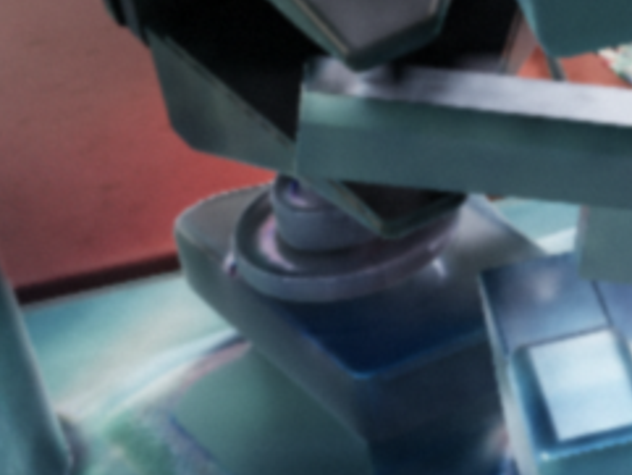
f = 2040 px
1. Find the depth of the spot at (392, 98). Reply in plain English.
The spot at (392, 98) is at a depth of 25.2cm.
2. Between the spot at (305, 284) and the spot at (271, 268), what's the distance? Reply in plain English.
distance from the spot at (305, 284) to the spot at (271, 268) is roughly 0.8cm
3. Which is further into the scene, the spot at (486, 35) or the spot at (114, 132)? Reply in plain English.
Ranking the spot at (486, 35) and the spot at (114, 132) by depth, the farther comes out as the spot at (114, 132).
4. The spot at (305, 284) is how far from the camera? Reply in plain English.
From the viewpoint of this photo, the spot at (305, 284) is 35.4cm away.
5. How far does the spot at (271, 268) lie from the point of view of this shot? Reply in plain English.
The spot at (271, 268) lies at roughly 35.9cm from the camera.
